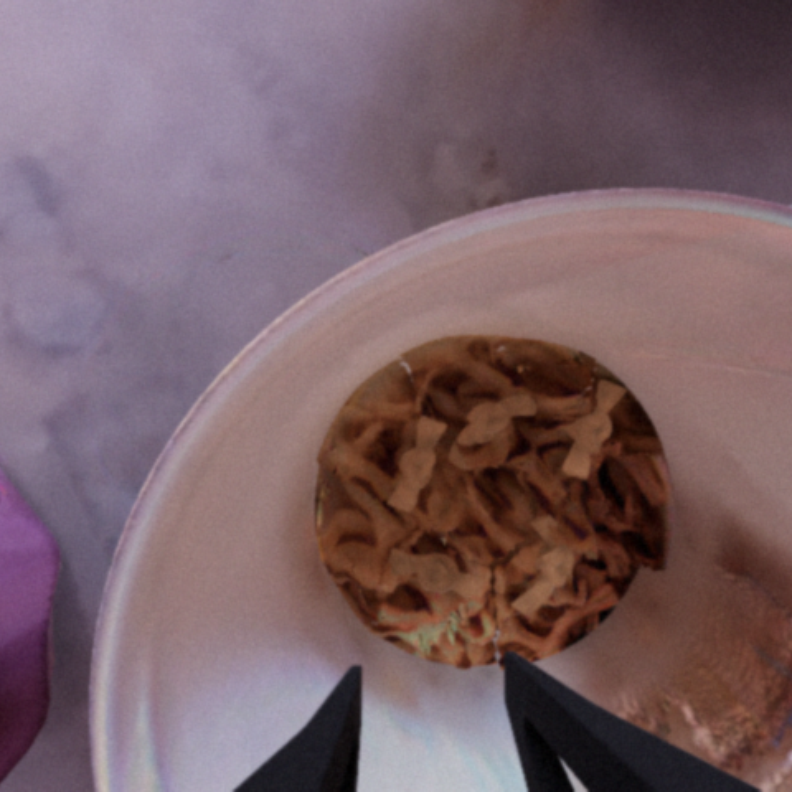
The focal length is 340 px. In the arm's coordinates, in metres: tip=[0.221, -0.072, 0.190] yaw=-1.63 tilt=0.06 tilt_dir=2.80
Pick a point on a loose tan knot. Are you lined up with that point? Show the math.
Loose tan knot: at (589, 424)
Going straight down, the gripper lands at: (412, 503)
Offset right in the picture ≈ 0.118 m
Offset up in the picture ≈ 0.055 m
Picture right, in the arm's axes = (cos(yaw), sin(yaw)) = (cos(-1.63), sin(-1.63)) = (-0.059, -0.998)
Picture up, in the arm's axes = (-sin(yaw), cos(yaw)) = (0.998, -0.059)
Move = offset right × picture right + offset up × picture up = 0.118 × (-0.059, -0.998) + 0.055 × (0.998, -0.059) = (0.048, -0.121) m
Target = tip + move = (0.221, -0.072) + (0.048, -0.121) = (0.269, -0.193) m
Distance to move = √(0.048² + (-0.121)²) = 0.130 m
Lined up (within 0.02 m)? 0.130 ≥ 0.02, so no
